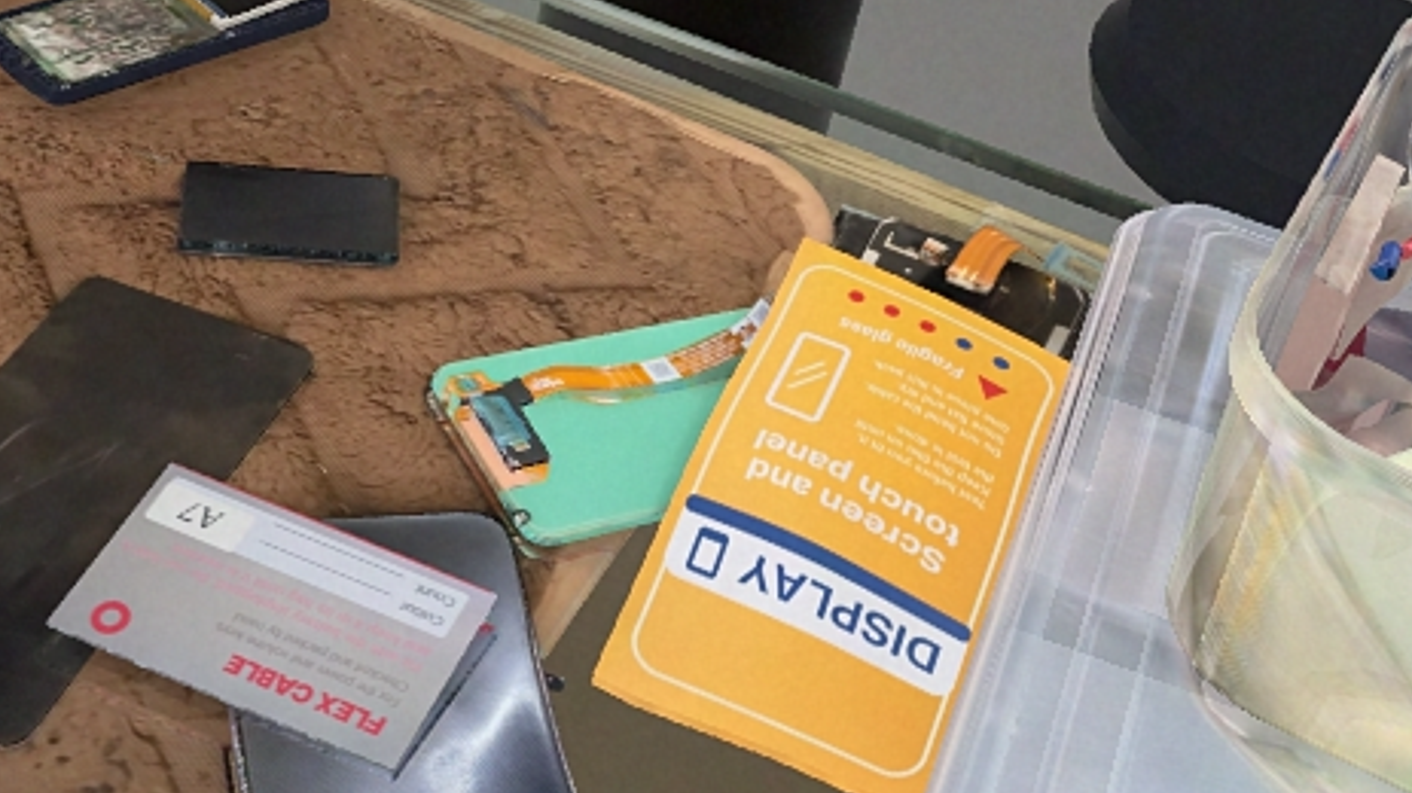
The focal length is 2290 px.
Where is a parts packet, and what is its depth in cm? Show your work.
Position in the image: (230, 599)
Opposite edges: (108, 542), (444, 683)
Size in the image = sqrt((444 - 108)^2 + (683 - 542)^2) = 364 px
Physical size: about 9.5 cm
Distance = focal length * physical size / size in the image = 2290 * 9.5 / 364 = 59.8 cm
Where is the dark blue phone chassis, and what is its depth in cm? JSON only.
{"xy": [291, 16], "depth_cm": 78.7}
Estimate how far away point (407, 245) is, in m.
0.723
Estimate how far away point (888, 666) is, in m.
0.630
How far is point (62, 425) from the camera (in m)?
0.631
